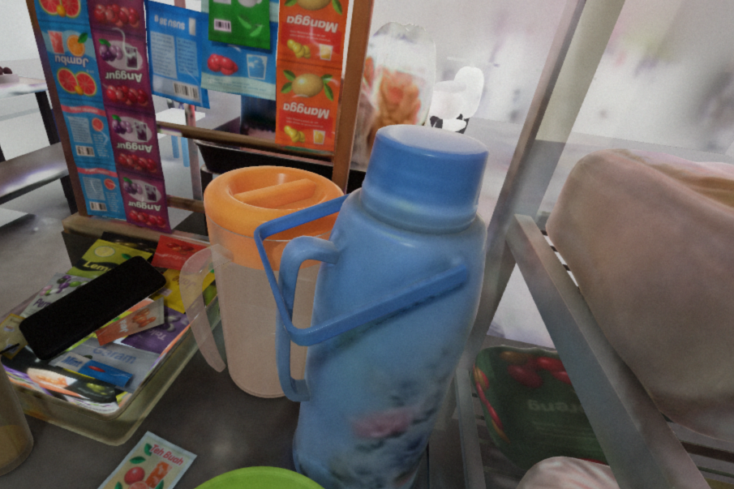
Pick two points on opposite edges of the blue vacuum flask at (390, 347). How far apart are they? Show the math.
True size ≈ 15.1 cm
Edges: (276, 368), (469, 334)
Size in pixels = √((469 − 276)² + (368 − 334)²) = 196 px
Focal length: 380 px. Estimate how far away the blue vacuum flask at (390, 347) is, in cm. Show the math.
Depth = focal length × true size ÷ size in pixels = 380 × 15.1 ÷ 196 = 29.3 cm
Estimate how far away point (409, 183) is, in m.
0.222
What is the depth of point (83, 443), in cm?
41.0
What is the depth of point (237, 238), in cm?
34.4
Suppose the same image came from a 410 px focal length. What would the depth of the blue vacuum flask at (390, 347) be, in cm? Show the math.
Depth = focal length × true size ÷ size in pixels = 410 × 15.1 ÷ 196 = 31.6 cm
